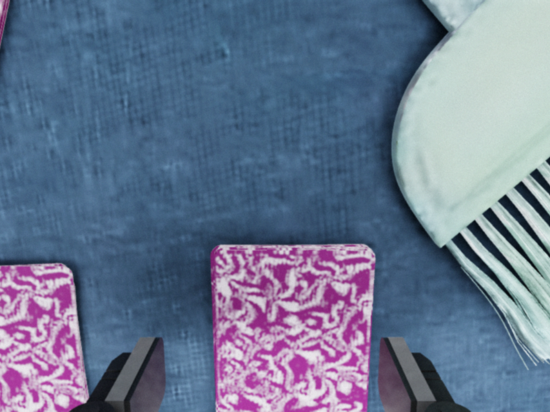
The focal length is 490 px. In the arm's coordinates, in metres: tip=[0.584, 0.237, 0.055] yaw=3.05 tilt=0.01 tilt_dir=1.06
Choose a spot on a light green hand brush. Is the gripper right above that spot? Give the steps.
Light green hand brush: pixel (512, 67)
Spot straight below the gripper: (272, 337)
Offset right in the image ≈ 0.076 m
Offset up in the image ≈ 0.096 m
Image right, in the arm's axes = (cos(yaw), sin(yaw)) = (cos(3.05), sin(3.05)) = (-0.996, 0.091)
Image up, in the arm's axes = (-sin(yaw), cos(yaw)) = (-0.091, -0.996)
Move = offset right × image right + offset up × image up = 0.076 × (-0.996, 0.091) + 0.096 × (-0.091, -0.996) = (-0.084, -0.089) m
Target = tip + move = (0.584, 0.237) + (-0.084, -0.089) = (0.500, 0.148) m
Length of the move = √((-0.084)² + (-0.089)²) = 0.122 m
Lined up (within 0.02 m)? 0.122 ≥ 0.02, so no
